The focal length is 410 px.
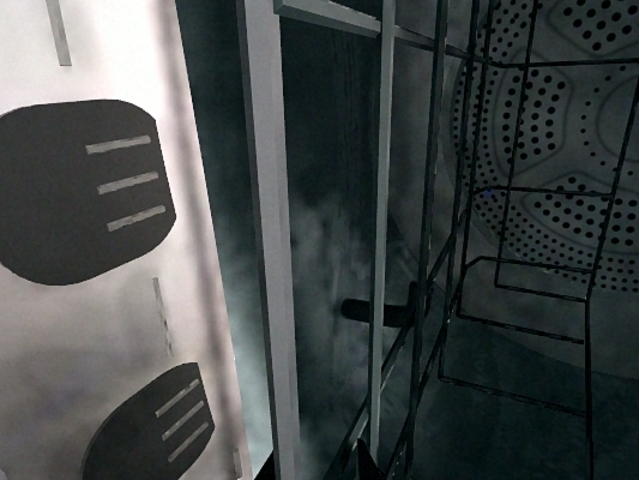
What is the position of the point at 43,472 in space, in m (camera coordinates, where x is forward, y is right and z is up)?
(0.090, -0.058, -0.049)

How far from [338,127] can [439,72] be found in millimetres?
332

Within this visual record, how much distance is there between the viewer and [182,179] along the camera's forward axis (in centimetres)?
10.2

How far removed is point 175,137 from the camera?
98 millimetres

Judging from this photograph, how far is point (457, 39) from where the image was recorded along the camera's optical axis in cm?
44.3

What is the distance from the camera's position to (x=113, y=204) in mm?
88

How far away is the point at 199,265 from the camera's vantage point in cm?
11.1

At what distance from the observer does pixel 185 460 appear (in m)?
0.120

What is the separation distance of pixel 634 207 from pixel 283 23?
14.84 inches

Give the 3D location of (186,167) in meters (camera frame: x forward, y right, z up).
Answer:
(0.102, -0.032, 0.018)

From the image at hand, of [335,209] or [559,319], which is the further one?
[559,319]

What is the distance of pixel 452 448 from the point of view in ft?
1.201

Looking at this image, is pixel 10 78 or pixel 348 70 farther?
pixel 348 70

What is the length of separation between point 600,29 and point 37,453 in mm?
480

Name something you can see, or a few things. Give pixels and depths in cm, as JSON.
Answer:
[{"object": "wire rack", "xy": [264, 21], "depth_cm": 5.2}]

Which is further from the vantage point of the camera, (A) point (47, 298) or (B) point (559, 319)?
(B) point (559, 319)

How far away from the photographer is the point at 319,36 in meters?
0.371
